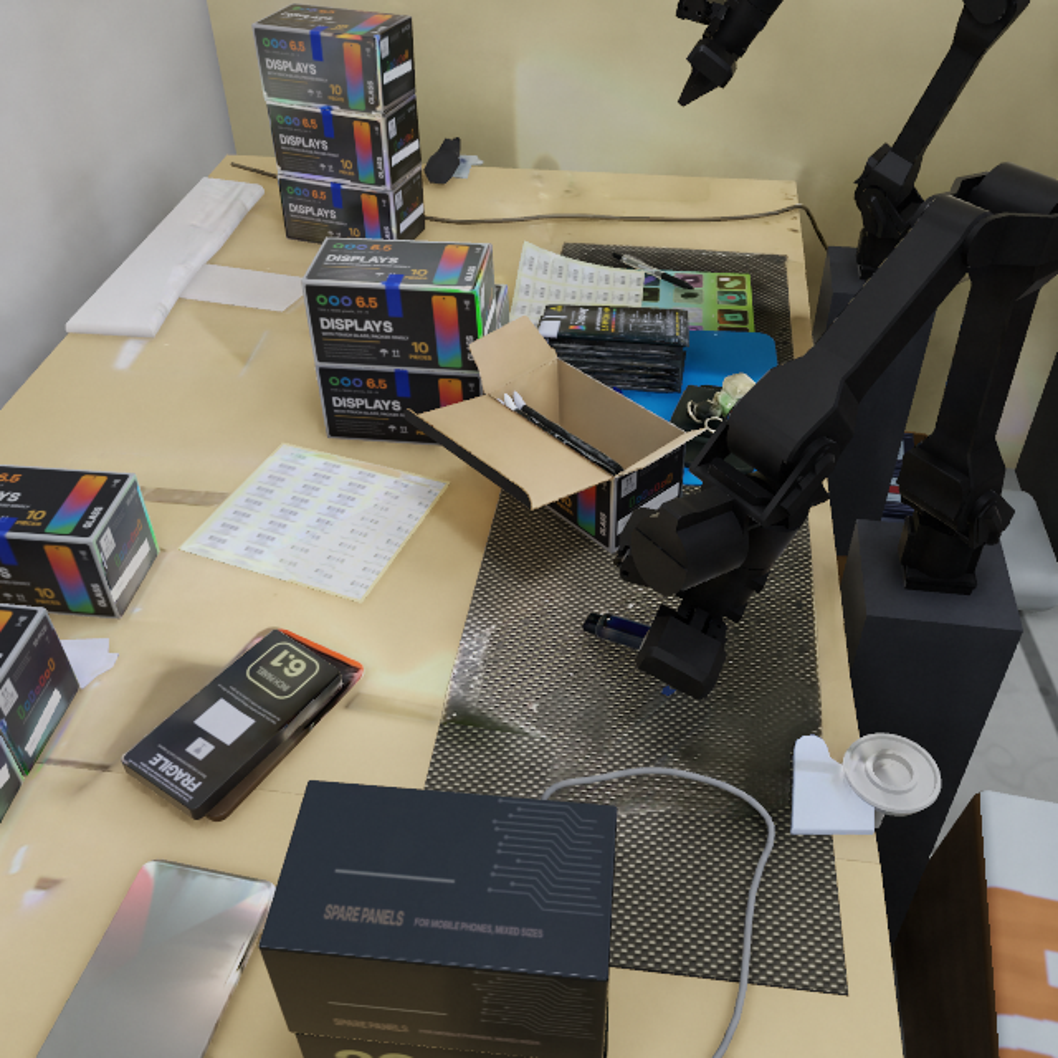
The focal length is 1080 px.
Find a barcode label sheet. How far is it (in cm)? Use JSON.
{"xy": [298, 523], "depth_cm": 111.6}
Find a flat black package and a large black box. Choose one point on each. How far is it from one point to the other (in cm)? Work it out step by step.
Flat black package: at (275, 706), depth ≈ 90.3 cm
Large black box: at (470, 911), depth ≈ 57.1 cm
Difference across the image ≈ 18.9 cm
Depth difference = 90.3 - 57.1 = 33.2 cm
Distance = √(difference across the image² + depth difference²) = √(18.9² + 33.2²) = 38.2 cm
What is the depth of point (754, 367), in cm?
132.3
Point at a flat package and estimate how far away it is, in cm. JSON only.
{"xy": [352, 676], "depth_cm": 94.8}
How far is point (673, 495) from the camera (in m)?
1.10
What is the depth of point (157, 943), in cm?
76.5
